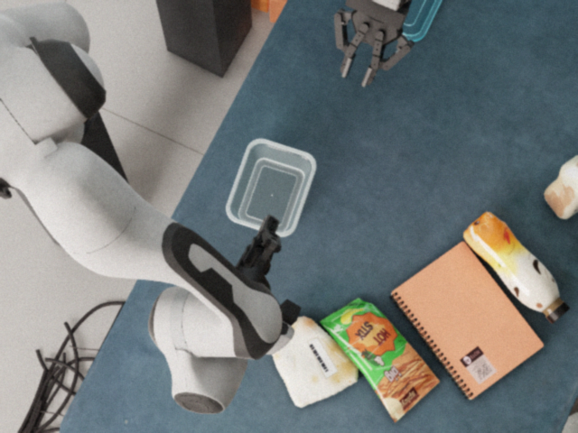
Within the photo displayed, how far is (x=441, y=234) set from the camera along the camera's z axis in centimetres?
219.0

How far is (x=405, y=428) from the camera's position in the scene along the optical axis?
2.114m

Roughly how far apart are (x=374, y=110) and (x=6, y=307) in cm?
105.2

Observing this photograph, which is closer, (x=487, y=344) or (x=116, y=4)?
(x=487, y=344)

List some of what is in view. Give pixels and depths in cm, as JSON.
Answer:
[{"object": "orange white drink bottle", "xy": [522, 269], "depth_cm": 211.0}, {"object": "clear plastic container", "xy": [265, 165], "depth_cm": 221.4}, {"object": "orange spiral notebook", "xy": [487, 351], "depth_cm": 212.9}]

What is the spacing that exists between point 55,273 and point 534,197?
45.29 inches

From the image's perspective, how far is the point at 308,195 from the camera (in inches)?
86.83

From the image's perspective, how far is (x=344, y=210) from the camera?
2.199 m

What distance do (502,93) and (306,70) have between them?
32.7cm

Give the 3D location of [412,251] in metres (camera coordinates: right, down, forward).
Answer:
(0.198, 0.056, 2.183)

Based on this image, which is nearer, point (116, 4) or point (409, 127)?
point (409, 127)

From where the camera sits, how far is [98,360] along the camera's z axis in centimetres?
213.9

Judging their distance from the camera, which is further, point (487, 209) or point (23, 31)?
point (487, 209)

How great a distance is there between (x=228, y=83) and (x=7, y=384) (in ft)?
2.661

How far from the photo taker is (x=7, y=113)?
1.556 metres

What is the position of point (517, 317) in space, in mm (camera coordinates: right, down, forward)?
(360, 161, 2143)

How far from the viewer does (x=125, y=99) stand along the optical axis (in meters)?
3.003

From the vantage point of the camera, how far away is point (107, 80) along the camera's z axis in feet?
9.888
